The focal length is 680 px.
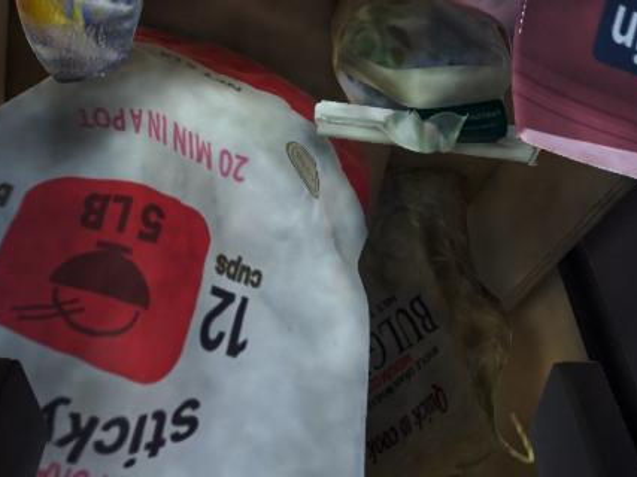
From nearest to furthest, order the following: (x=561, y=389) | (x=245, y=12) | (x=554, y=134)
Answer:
1. (x=561, y=389)
2. (x=554, y=134)
3. (x=245, y=12)

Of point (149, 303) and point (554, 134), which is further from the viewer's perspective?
point (149, 303)

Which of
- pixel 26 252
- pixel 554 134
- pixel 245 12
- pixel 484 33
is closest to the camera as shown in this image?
pixel 554 134

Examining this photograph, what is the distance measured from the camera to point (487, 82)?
0.288 m

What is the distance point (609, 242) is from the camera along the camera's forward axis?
374 millimetres

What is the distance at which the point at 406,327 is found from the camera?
15.64 inches

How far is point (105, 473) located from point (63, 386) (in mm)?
31

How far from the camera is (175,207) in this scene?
256 mm

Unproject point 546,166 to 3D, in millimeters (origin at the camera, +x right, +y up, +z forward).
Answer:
(135, 43, 402)

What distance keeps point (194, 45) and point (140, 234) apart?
0.155 m

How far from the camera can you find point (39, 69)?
15.20 inches

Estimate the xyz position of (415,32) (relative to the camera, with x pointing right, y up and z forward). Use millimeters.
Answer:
(46, 99, 324)

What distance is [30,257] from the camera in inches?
9.15

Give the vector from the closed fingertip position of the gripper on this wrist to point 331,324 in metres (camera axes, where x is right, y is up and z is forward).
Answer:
(0.010, -0.015, 0.136)

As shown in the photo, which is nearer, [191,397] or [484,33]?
[191,397]

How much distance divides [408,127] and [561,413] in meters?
0.200

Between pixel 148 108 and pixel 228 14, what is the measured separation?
0.113 m

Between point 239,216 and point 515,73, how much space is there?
0.132 m

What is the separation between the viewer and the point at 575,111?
18.2 centimetres

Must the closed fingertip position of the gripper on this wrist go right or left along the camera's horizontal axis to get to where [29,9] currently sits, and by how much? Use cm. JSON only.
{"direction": "left", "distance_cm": 8.3}

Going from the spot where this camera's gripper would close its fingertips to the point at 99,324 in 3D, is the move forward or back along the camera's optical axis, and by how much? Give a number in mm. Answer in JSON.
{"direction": "forward", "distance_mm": 97}

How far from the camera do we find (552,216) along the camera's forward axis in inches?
15.19

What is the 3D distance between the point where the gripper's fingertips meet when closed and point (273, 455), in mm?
102

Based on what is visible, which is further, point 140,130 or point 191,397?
point 140,130

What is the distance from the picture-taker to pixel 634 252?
13.96 inches

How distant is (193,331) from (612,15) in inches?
6.46

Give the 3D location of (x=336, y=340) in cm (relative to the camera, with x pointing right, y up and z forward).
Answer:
(0.7, -3.8, 25.6)
